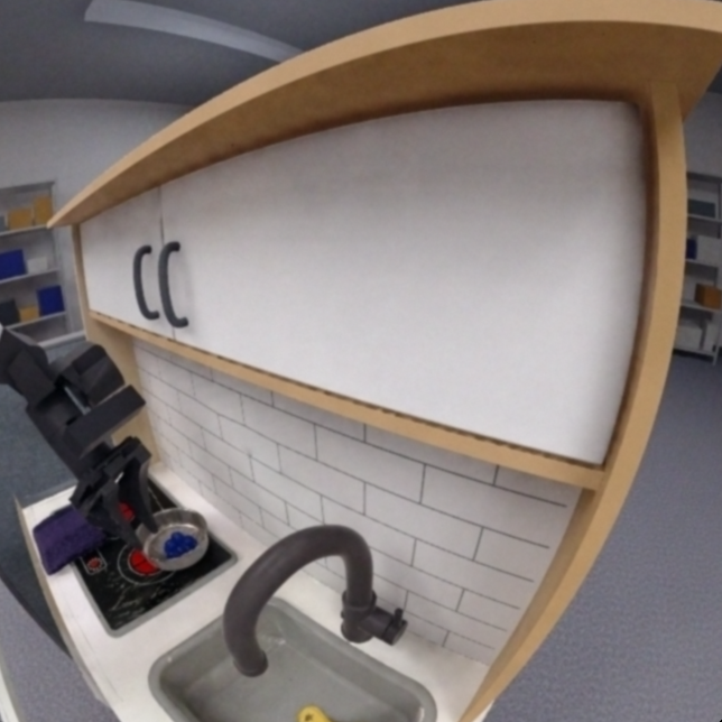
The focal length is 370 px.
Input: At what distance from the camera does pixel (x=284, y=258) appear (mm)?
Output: roughly 178 millimeters
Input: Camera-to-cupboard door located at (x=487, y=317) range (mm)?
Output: roughly 129 millimeters
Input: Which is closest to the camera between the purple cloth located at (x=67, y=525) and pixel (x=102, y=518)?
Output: pixel (x=102, y=518)
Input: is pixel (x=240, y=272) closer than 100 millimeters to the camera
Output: nope
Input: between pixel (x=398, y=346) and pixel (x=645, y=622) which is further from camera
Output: pixel (x=645, y=622)
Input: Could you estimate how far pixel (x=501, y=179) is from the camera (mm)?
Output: roughly 110 millimeters
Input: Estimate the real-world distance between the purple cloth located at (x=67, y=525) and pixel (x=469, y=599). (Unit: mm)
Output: roughly 521 millimeters
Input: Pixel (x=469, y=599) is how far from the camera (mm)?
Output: roughly 257 millimeters
